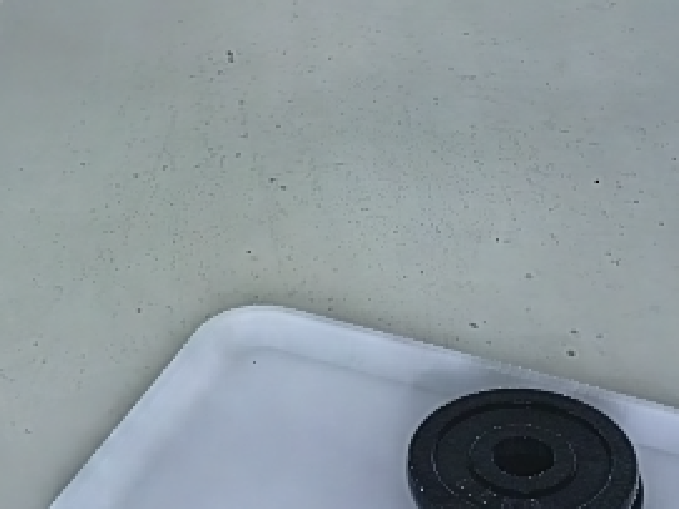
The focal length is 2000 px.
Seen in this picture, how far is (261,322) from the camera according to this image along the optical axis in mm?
941

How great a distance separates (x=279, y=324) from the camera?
37.02 inches

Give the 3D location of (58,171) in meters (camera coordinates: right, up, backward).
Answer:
(-0.151, 0.045, -1.075)

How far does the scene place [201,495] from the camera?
84.9 centimetres

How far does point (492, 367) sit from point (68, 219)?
0.840 ft

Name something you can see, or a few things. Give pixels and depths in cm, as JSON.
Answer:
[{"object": "white tray", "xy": [194, 477], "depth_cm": 85.8}]

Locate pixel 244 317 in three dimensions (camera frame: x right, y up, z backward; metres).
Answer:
(-0.045, -0.029, -0.940)

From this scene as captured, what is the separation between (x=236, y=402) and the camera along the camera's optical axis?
2.957ft

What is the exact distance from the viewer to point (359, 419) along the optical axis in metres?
0.891

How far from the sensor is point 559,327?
3.135 feet

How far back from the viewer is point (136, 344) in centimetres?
94.6

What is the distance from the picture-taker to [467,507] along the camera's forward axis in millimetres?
798
